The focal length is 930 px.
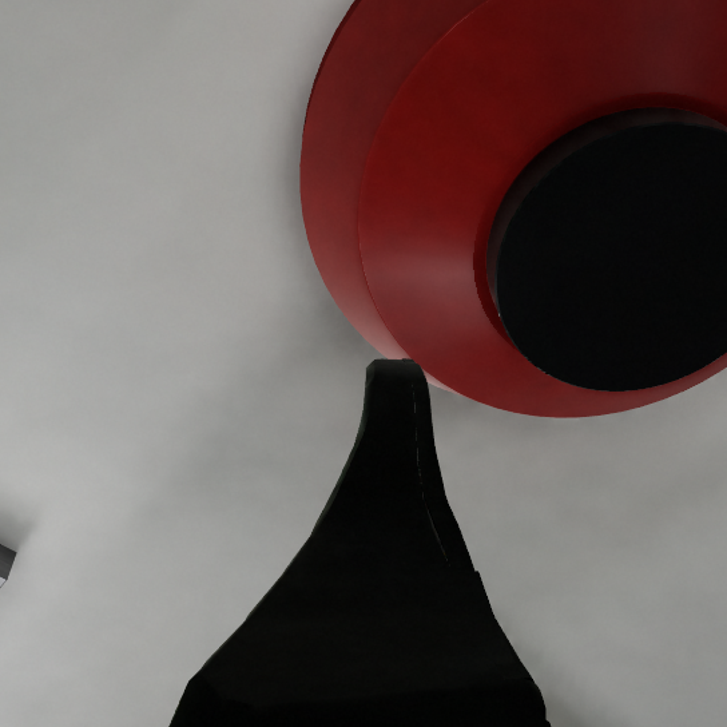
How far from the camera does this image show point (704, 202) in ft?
0.46

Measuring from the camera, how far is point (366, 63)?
0.512 feet

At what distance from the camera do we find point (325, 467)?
22.9cm

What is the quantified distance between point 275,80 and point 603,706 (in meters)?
0.21

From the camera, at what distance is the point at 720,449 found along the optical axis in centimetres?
23.4

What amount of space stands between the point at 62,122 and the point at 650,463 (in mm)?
159

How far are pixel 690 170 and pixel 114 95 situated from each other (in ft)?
0.35

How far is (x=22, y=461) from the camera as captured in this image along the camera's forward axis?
0.727 ft

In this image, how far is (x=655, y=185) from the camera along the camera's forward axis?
13.9cm

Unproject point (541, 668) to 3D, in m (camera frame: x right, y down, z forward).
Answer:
(0.052, 0.089, 0.273)

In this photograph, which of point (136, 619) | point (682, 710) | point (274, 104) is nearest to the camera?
point (274, 104)

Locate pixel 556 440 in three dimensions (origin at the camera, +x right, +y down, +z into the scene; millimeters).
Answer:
(47, 19, 229)

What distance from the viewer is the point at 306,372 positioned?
21.4cm

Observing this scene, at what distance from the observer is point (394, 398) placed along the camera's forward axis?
105 mm

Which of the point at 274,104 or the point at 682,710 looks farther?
the point at 682,710

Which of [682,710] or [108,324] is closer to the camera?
[108,324]

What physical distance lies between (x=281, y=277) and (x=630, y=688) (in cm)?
17.0
